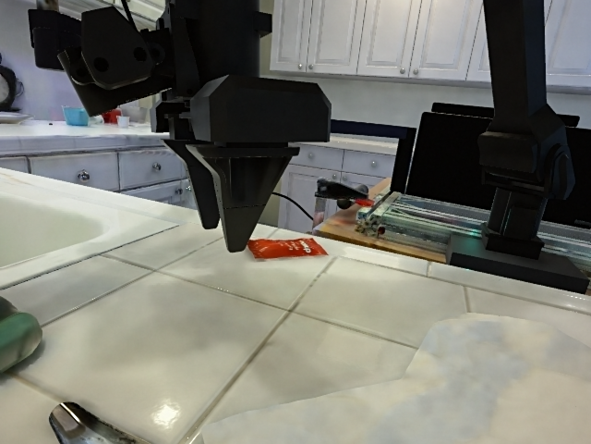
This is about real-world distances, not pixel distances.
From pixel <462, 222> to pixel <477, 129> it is 26.4 centimetres.
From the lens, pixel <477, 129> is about 71.1 centimetres away.
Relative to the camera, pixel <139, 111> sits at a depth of 195.6 centimetres.
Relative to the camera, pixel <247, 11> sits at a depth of 20.1 centimetres.
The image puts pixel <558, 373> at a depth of 17.2 centimetres.
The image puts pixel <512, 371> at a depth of 17.5 centimetres.
